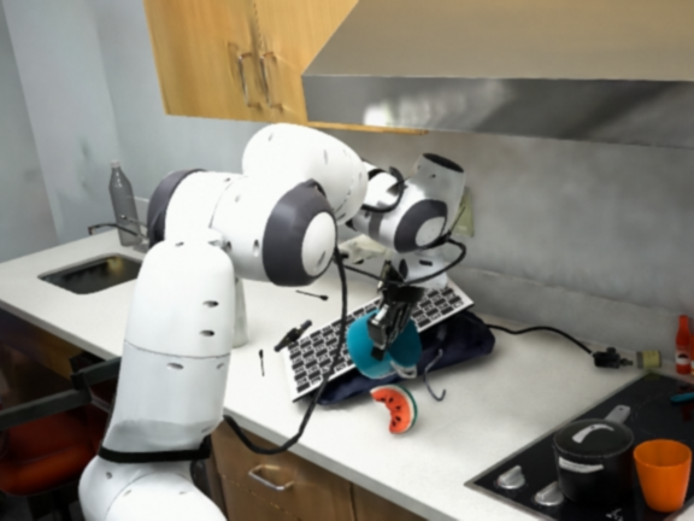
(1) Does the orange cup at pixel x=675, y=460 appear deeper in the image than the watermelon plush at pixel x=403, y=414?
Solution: no
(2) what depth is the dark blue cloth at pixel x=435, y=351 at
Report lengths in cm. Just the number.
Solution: 188
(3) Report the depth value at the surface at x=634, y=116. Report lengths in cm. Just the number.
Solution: 104
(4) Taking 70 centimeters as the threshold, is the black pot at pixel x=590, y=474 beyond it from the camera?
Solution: yes
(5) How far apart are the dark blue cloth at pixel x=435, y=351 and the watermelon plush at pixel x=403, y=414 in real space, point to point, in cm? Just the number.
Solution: 22
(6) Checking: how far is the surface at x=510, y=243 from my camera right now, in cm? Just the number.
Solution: 207
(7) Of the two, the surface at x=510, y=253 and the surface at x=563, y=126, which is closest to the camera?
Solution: surface at x=563, y=126
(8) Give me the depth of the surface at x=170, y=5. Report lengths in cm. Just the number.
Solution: 216
